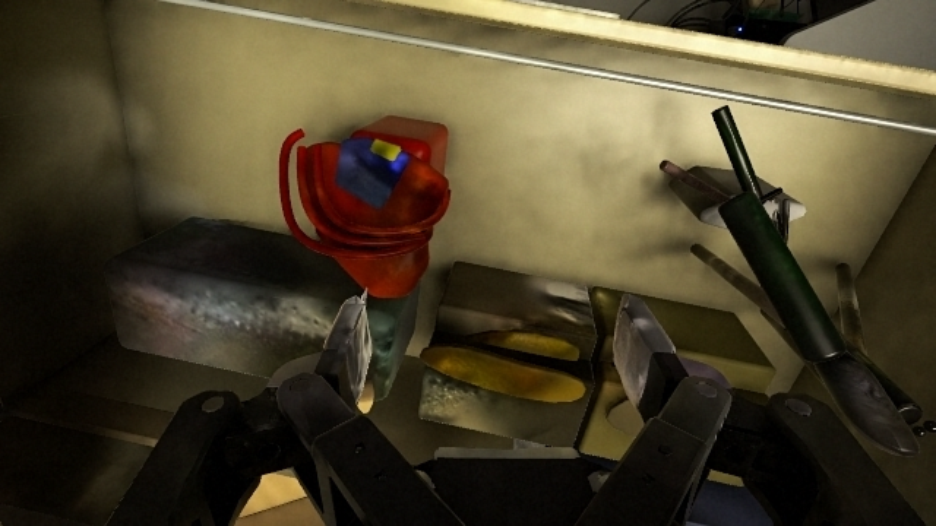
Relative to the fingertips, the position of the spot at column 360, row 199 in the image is higher.
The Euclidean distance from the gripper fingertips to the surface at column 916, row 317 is 34.1 centimeters.
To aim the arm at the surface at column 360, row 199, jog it 7.6 centimeters left and 0.1 centimeters up.
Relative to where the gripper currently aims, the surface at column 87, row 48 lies 30.6 centimeters left and 8.5 centimeters up.
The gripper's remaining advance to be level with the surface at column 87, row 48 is 24.4 centimeters.
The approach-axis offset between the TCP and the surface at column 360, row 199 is 12.2 centimeters.
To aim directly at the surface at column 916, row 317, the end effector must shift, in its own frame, down.
